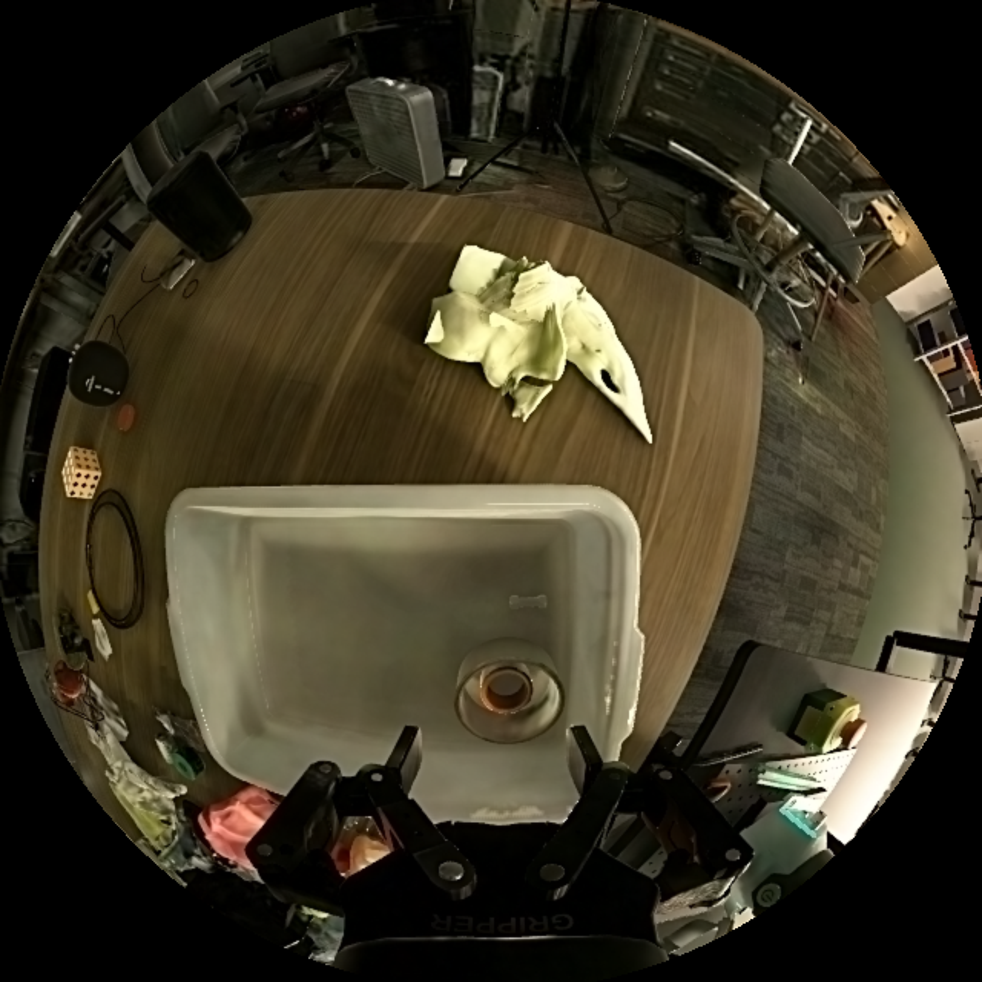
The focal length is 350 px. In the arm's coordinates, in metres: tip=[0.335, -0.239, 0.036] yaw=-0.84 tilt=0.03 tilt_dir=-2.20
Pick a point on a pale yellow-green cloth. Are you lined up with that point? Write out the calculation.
Pale yellow-green cloth: pixel (500, 327)
Spot straight below the gripper: (492, 665)
Gap right in the picture ≈ 0.008 m
Gap up in the picture ≈ 0.264 m
Picture right, in the arm's axes = (cos(yaw), sin(yaw)) = (cos(-0.84), sin(-0.84)) = (0.667, -0.745)
Picture up, in the arm's axes = (-sin(yaw), cos(yaw)) = (0.745, 0.667)
Move = gap right · picture right + gap up · picture up = 0.008 · (0.667, -0.745) + 0.264 · (0.745, 0.667) = (0.202, 0.170) m
Target = tip + move = (0.335, -0.239) + (0.202, 0.170) = (0.537, -0.069) m
Length of the move = √(0.202² + 0.170²) = 0.264 m
Lined up (within 0.02 m)? 0.264 ≥ 0.02, so no
